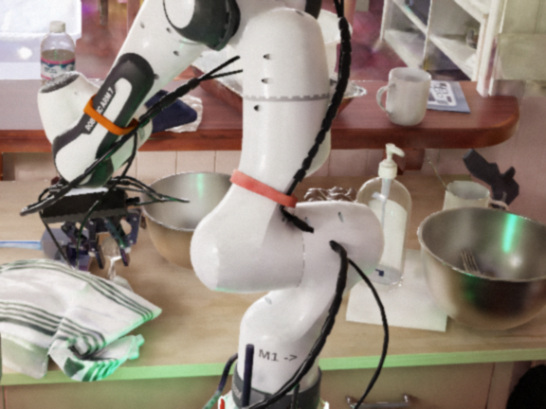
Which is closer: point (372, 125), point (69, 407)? Point (69, 407).
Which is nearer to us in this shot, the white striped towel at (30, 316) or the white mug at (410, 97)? The white striped towel.
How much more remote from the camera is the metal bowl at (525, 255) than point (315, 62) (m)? 0.62 meters.
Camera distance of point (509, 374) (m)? 1.95 meters.
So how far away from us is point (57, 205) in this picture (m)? 1.82 meters.
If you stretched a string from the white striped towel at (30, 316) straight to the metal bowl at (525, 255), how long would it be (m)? 0.86 meters.
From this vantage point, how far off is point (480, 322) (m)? 1.88 meters.
